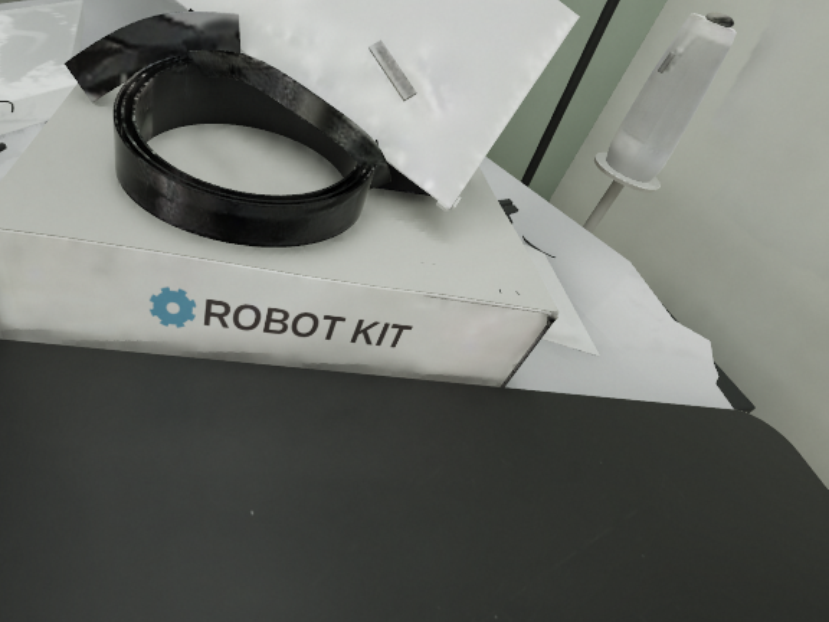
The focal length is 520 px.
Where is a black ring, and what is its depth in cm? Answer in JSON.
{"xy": [171, 59], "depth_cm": 44.3}
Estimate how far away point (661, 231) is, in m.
1.581
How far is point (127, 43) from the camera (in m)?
0.440
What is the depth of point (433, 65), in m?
0.461
